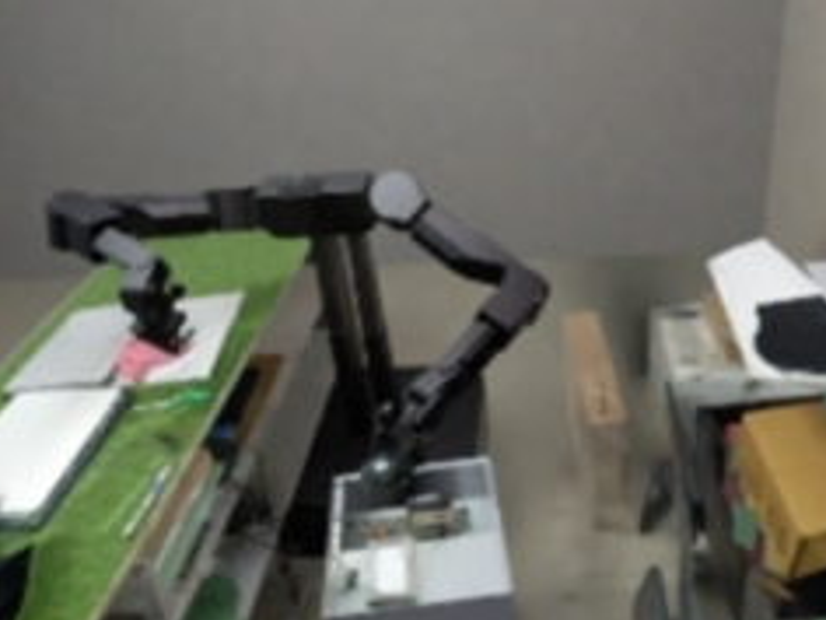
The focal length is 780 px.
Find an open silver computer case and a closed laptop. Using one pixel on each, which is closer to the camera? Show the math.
Open silver computer case: pixel (481, 597), depth: about 142.1 cm
Closed laptop: pixel (61, 425), depth: about 158.4 cm
Compare the depths: 142.1 < 158.4
Closer to the camera: open silver computer case
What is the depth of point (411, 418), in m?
1.524
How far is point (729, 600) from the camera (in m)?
1.937
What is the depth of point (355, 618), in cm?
142.4
